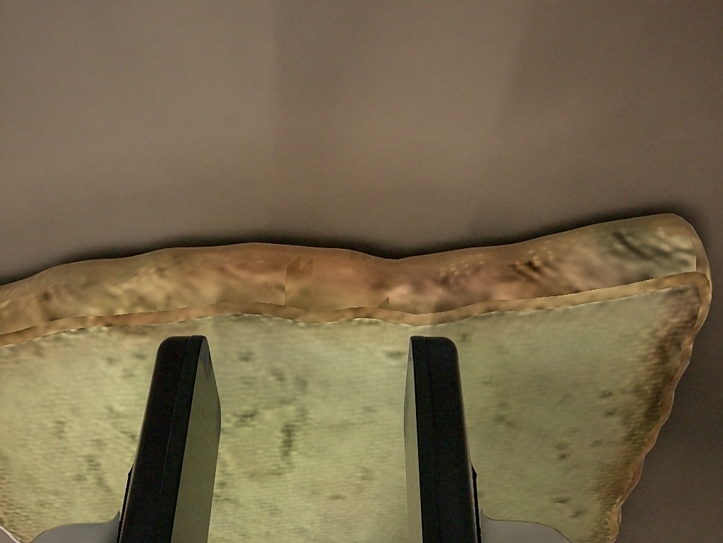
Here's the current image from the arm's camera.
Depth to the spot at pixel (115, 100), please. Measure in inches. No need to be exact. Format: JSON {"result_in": 5}
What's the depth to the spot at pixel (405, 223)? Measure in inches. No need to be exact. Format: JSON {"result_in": 6}
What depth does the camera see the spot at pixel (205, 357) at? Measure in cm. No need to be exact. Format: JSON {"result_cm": 12}
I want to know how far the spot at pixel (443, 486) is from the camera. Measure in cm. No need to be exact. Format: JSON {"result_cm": 10}
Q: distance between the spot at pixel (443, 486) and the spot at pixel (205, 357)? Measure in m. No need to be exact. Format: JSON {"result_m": 0.04}
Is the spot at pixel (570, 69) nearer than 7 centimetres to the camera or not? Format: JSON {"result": false}
